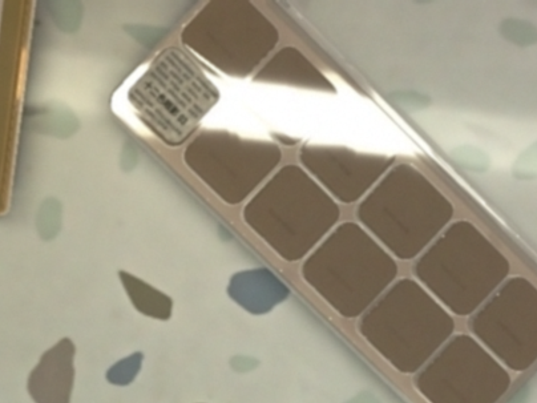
To get my fingers lined up with the long clear palette near (238,103), which way and how far do I move sideways (cm)?
1.8cm right
Which way should I jog the tool to line it up with pixel (73,261), left or right?
left
Still short of the long clear palette near (238,103) after the jaws advance 10cm straight ahead? Return a boolean.
true
